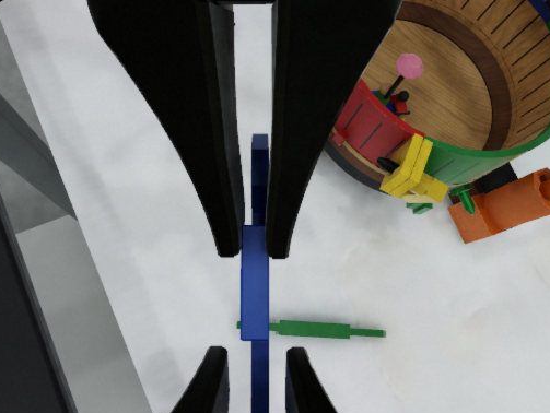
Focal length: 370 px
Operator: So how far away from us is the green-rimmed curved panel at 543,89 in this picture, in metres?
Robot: 0.311 m.
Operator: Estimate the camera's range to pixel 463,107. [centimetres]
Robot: 35.8 cm.
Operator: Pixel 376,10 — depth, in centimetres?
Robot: 6.8 cm.
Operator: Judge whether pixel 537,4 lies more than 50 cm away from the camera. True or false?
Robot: False.
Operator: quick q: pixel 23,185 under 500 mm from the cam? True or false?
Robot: False.
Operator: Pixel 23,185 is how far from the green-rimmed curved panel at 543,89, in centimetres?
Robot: 116.8 cm.
